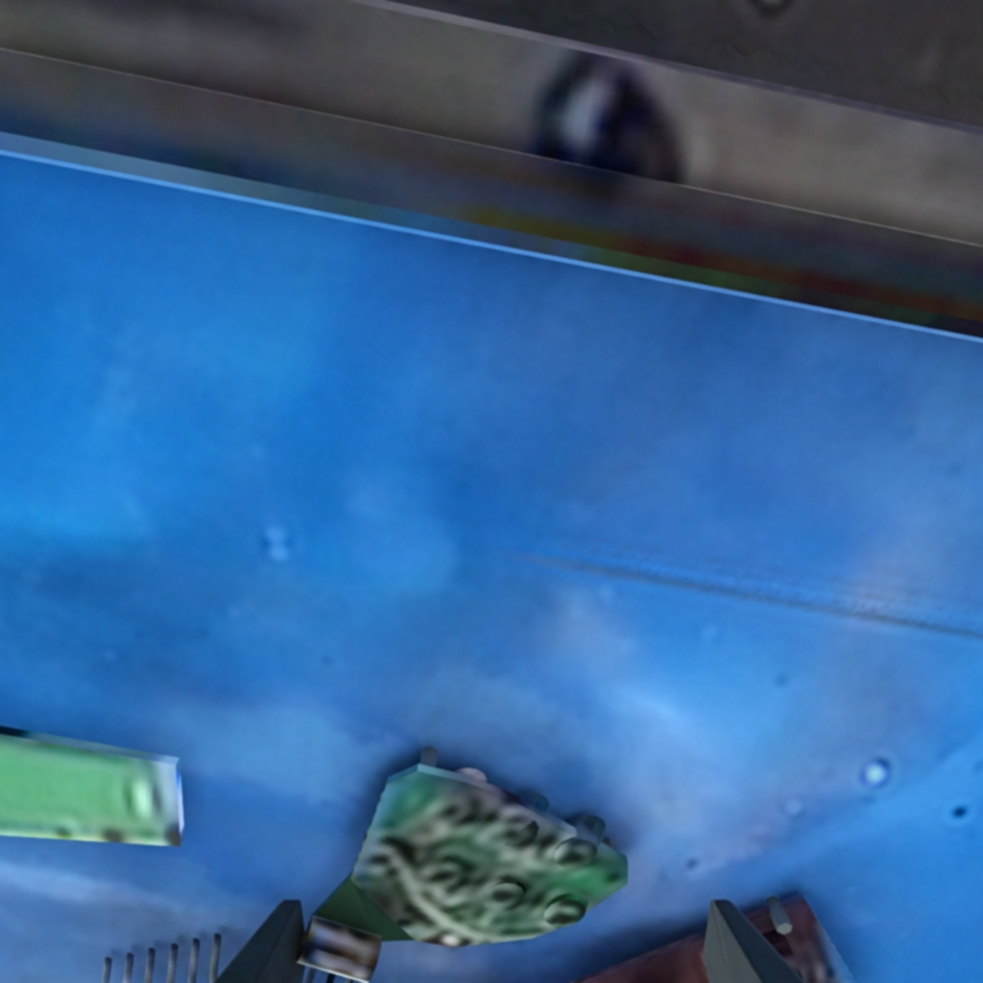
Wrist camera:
The TCP reaches pixel (x=797, y=947) after a tool-frame translation of 5.7 centimeters right, 1.5 centimeters down and 0.7 centimeters forward.
To touch pixel (x=476, y=778), the robot must shift its gripper 0.5 centimeters left, 2.6 centimeters up and 0.7 centimeters forward.
Along the camera's viewing axis, pixel (x=216, y=944) is 12.6 centimeters out.
To reach pixel (x=216, y=944), the hand has to go left.
